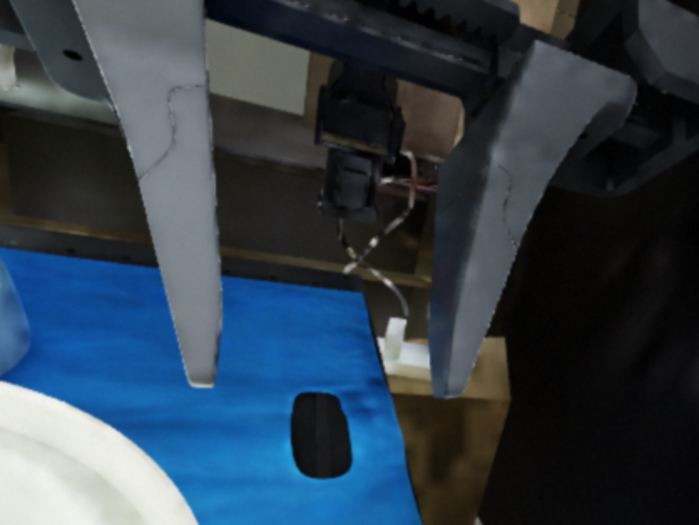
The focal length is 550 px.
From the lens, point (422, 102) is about 112.9 centimeters away.
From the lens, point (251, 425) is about 26.6 centimeters away.
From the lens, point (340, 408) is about 28.7 centimeters away.
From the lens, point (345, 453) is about 25.1 centimeters away.
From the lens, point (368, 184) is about 66.4 centimeters away.
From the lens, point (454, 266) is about 12.6 centimeters away.
